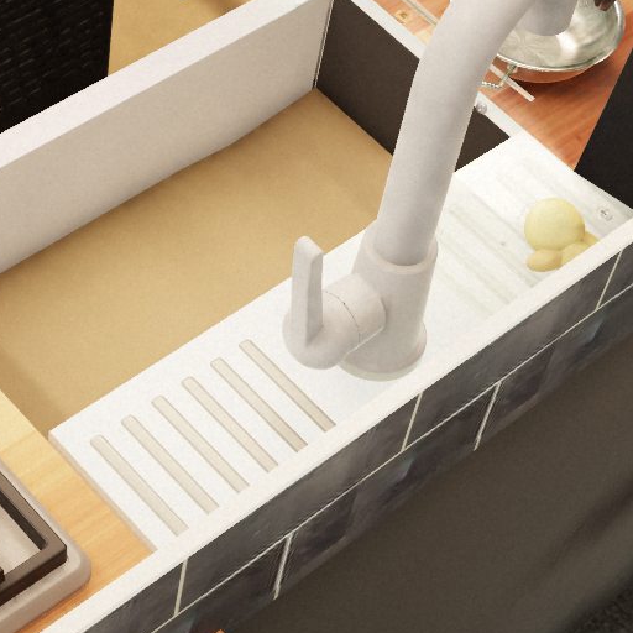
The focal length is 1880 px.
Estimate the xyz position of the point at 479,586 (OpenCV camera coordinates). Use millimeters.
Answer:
(94, 156, 1089)

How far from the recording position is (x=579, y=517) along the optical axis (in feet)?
3.782

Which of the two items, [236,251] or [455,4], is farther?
[236,251]

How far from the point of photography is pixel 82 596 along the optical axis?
795 mm

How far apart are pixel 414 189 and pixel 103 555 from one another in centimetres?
20.5

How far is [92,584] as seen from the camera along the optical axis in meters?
0.799

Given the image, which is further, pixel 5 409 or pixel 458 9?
pixel 5 409

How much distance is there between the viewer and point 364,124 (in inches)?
43.45

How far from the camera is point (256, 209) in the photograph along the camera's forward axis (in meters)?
1.067

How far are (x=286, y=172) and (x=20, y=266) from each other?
169mm

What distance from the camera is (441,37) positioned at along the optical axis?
0.740 m

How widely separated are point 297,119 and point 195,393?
0.955 feet

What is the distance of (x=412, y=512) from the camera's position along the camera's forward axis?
88.8cm

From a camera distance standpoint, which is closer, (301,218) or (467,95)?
(467,95)

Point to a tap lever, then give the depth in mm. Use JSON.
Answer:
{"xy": [317, 344], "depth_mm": 828}

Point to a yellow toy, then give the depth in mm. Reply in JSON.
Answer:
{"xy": [556, 247], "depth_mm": 930}

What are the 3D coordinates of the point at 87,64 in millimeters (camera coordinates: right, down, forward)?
(-173, -190, 1415)

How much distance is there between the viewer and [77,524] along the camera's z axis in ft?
2.673

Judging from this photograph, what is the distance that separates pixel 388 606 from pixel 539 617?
32.8 centimetres
